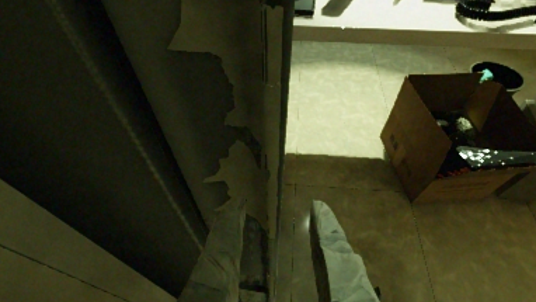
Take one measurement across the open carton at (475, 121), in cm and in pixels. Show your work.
Actual span ≈ 62.9 cm
Endpoints: (472, 73), (482, 197)
Span in the image = √((482 - 472)² + (197 - 73)²) = 124 px
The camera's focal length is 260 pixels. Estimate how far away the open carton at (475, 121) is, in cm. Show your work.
Depth = focal length × actual span / span in the image = 260 × 62.9 / 124 = 131.9 cm
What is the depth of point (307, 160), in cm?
150.5
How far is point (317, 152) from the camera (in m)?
1.541
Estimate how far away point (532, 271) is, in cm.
115.4
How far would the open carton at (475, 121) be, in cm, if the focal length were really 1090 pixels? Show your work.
Depth = focal length × actual span / span in the image = 1090 × 62.9 / 124 = 552.9 cm
